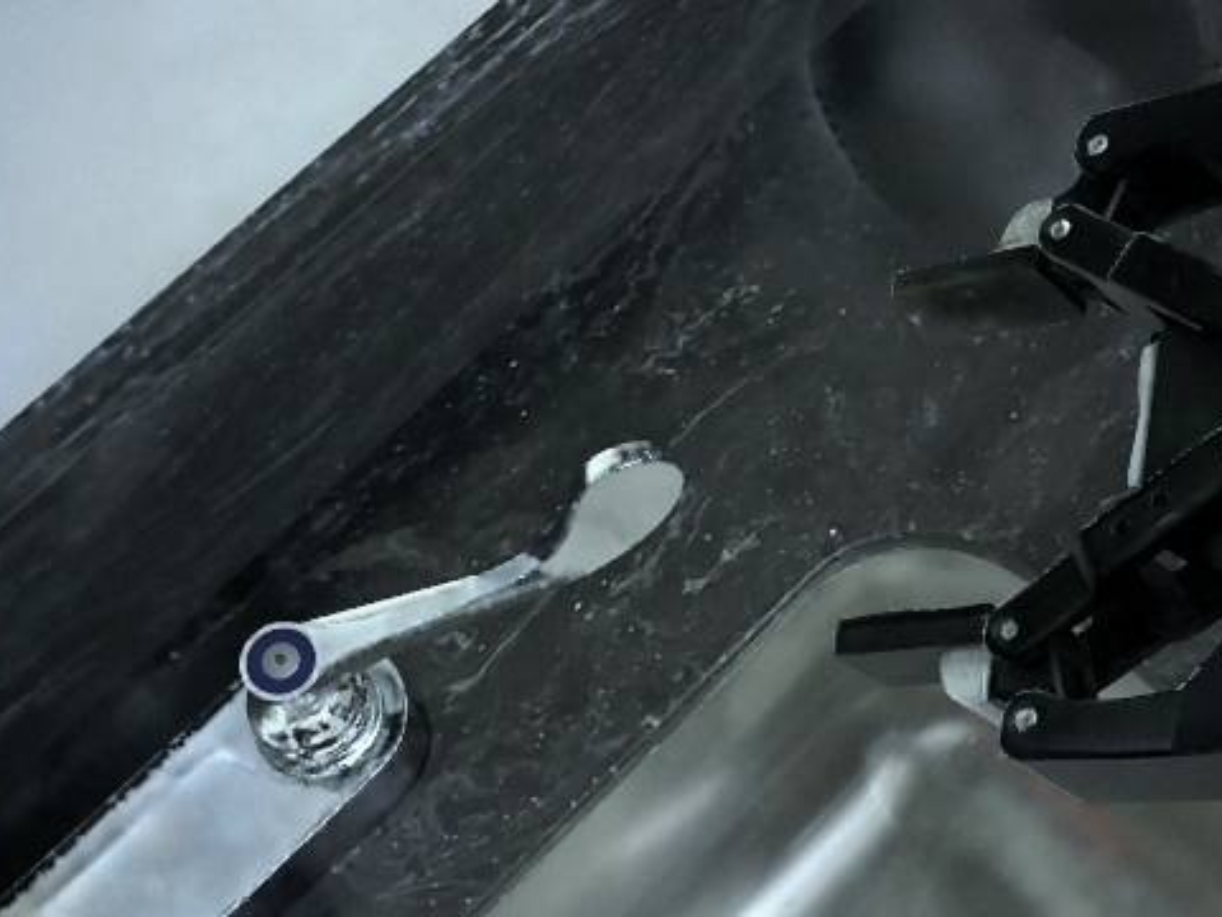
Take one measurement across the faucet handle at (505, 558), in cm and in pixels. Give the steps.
Actual span ~ 11.7 cm
Opposite edges: (249, 691), (681, 468)
Apparent span = sqrt((681 - 249)**2 + (691 - 468)**2) = 486 px
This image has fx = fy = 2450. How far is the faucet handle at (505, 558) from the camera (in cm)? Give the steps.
Distance = focal length * actual span / apparent span = 2450 * 11.7 / 486 = 59.0 cm
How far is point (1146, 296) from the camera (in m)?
0.473
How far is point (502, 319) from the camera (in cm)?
67.9
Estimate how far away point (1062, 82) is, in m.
0.710
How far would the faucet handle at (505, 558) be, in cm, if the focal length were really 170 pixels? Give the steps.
Distance = focal length * actual span / apparent span = 170 * 11.7 / 486 = 4.1 cm
